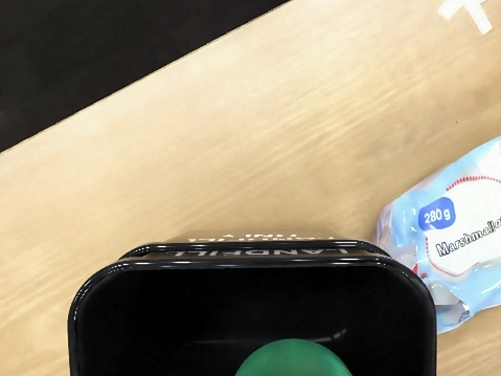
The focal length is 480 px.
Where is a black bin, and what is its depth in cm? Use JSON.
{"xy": [228, 237], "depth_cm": 36.4}
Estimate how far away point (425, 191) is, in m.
0.390
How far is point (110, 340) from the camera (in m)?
0.291
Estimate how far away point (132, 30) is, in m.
1.160
